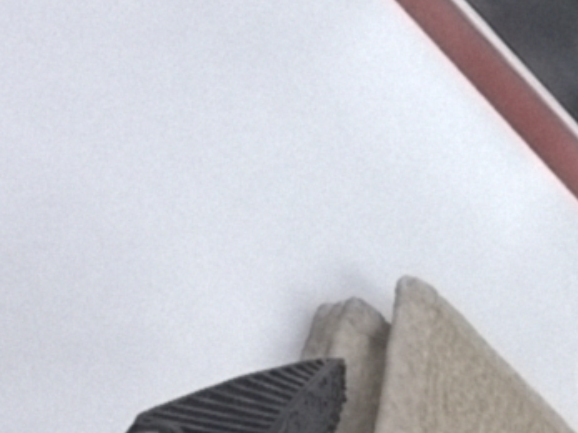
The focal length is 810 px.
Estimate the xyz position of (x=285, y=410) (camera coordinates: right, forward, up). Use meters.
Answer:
(0.000, 0.153, -0.036)

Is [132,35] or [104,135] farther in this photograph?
[132,35]

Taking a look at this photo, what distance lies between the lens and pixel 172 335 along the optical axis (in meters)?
0.273

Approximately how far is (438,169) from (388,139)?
38 millimetres

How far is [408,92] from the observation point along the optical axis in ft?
1.539

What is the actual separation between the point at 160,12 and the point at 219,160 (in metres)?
0.075

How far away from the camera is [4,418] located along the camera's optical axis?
22.8cm

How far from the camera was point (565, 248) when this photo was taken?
0.496 m

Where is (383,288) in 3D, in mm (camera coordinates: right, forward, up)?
(43, 354, -32)

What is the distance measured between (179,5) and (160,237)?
12.7 centimetres

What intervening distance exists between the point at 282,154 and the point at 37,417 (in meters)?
0.163

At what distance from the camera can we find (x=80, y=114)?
0.985 ft

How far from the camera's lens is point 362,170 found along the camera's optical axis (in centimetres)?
39.3

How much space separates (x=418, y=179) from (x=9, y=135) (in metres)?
0.213

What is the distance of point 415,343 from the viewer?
29.2cm

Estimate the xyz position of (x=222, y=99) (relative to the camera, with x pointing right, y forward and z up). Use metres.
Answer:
(-0.026, 0.354, 0.050)

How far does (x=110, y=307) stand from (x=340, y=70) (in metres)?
0.213

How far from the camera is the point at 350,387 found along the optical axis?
10.82 inches

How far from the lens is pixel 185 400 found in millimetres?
164
